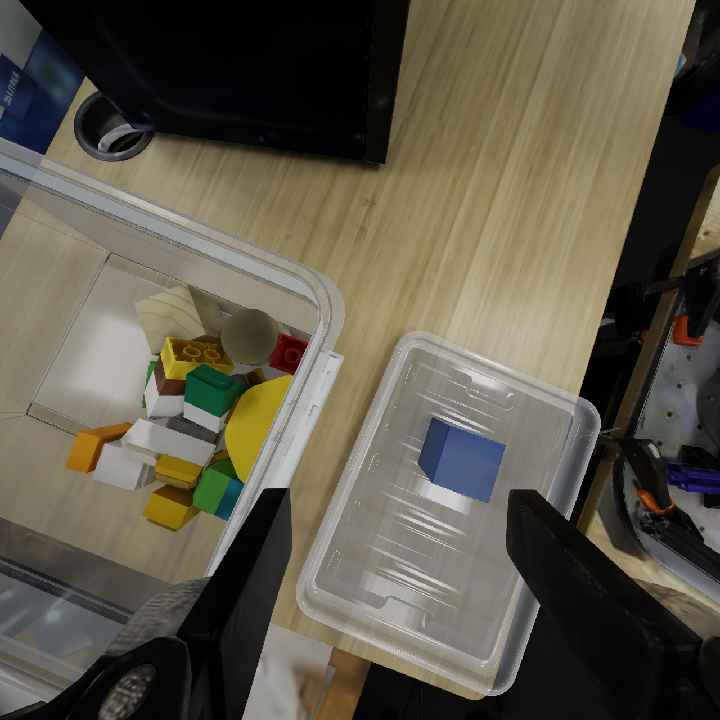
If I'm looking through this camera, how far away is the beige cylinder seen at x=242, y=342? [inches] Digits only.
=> 8.7
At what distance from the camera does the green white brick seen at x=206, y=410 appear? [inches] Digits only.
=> 7.8
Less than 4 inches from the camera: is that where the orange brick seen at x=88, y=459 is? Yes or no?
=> No
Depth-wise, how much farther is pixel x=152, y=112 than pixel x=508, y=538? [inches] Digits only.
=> 7.3
